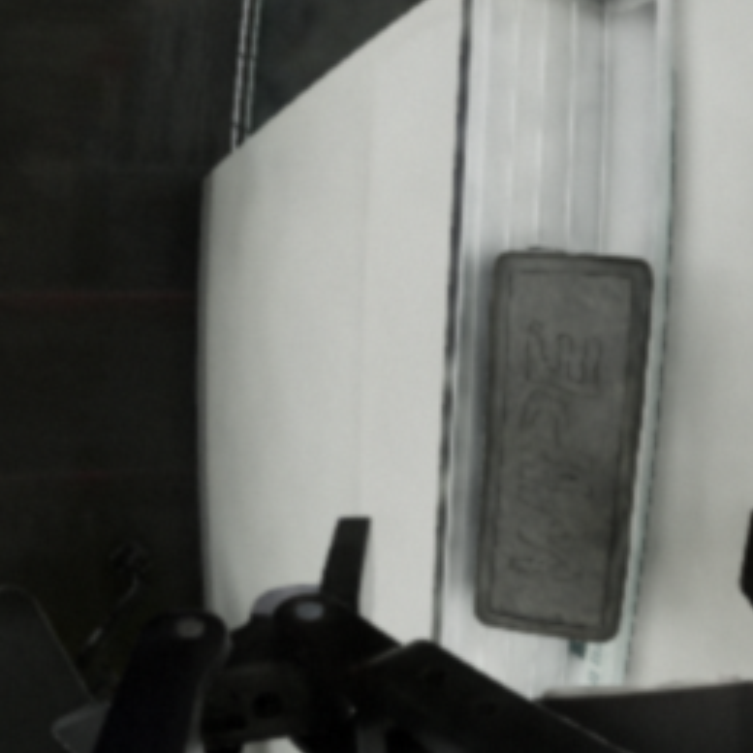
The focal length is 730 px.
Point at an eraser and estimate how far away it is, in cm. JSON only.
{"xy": [530, 550], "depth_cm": 23.2}
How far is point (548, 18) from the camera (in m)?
0.244
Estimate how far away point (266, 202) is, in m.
0.812
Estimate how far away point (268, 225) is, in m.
0.799
